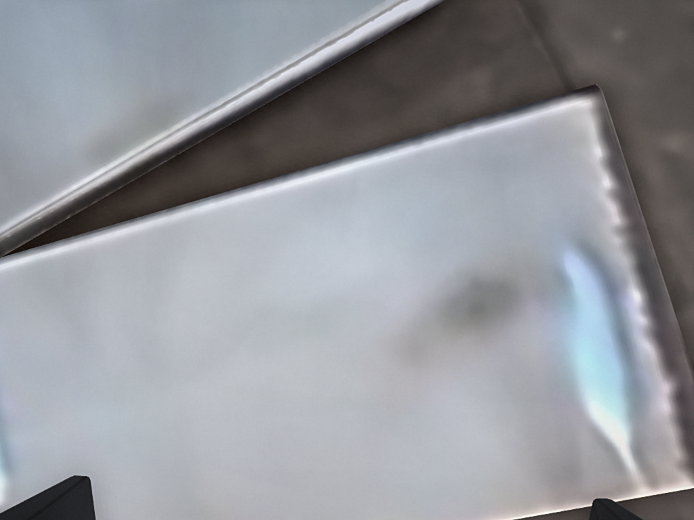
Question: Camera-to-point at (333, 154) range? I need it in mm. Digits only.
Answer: 139

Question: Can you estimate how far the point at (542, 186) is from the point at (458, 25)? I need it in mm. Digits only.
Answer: 44

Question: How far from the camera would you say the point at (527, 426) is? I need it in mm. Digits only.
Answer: 117

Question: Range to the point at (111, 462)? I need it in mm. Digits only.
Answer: 132

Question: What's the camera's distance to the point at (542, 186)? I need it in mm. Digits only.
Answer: 116

